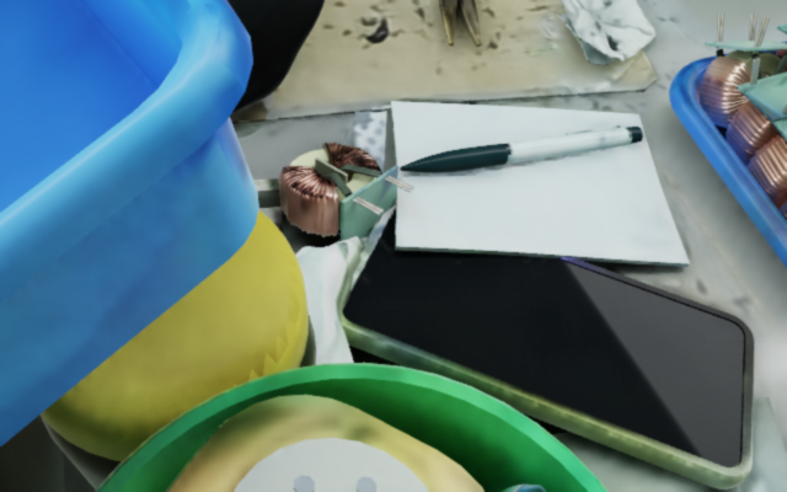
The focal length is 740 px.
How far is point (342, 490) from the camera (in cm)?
14.6
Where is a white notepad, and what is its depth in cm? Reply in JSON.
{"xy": [637, 226], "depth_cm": 33.3}
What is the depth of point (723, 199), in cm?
35.4
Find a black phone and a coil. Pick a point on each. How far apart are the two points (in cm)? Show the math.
Black phone: at (459, 316), depth ~ 28.5 cm
Coil: at (338, 198), depth ~ 29.5 cm
Difference in the image plane ~ 6.6 cm
Depth difference = 29.5 - 28.5 = 1.0 cm
Distance = sqrt(difference in the image plane**2 + depth difference**2) = sqrt(6.6**2 + 1.0**2) = 6.7 cm
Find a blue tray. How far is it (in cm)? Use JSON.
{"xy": [718, 146], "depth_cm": 33.8}
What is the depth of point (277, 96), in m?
0.361
